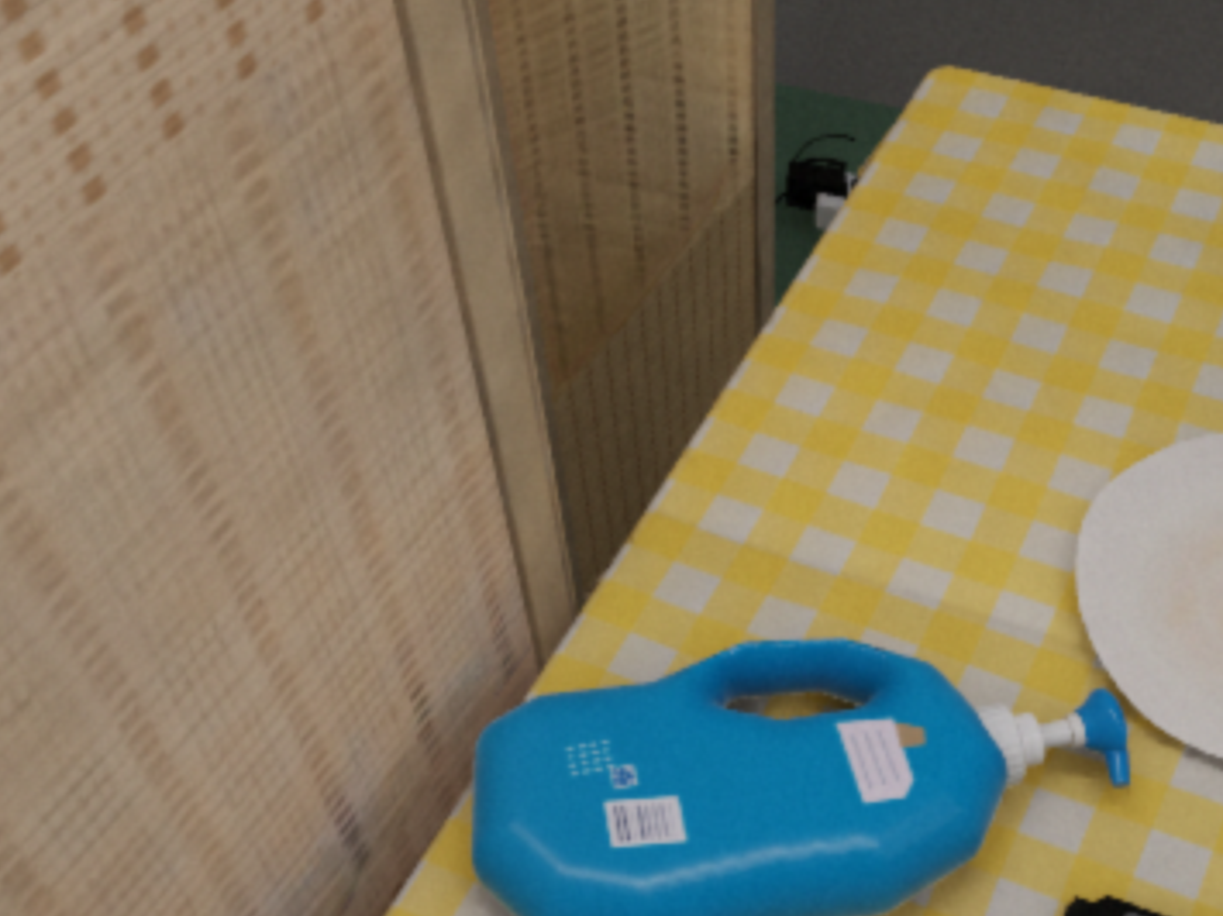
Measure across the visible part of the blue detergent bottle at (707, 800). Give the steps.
True span ≈ 24.3 cm
Edges: (472, 850), (994, 740)
Apparent span = √((994 − 472)² + (850 − 740)²) = 533 px
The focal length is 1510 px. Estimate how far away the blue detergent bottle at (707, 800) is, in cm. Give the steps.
Depth = focal length × true span ÷ apparent span = 1510 × 24.3 ÷ 533 = 68.8 cm
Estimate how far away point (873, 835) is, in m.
0.666
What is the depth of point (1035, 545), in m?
0.838
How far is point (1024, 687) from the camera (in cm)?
78.2
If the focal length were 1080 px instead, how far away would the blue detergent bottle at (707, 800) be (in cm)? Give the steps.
Depth = focal length × true span ÷ apparent span = 1080 × 24.3 ÷ 533 = 49.2 cm
